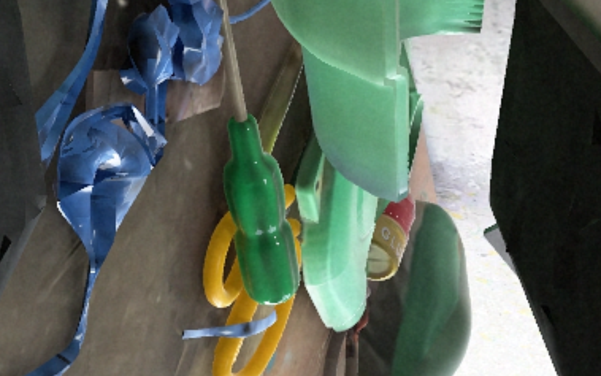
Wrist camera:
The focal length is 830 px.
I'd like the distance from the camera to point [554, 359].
roughly 0.064m
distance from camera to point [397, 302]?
roughly 0.600m
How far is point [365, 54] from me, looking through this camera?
roughly 0.085m
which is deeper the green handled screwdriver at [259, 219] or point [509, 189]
the green handled screwdriver at [259, 219]
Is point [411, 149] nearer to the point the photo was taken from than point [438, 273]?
yes
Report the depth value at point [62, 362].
roughly 0.223m
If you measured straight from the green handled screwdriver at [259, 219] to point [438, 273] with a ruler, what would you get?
roughly 0.358m
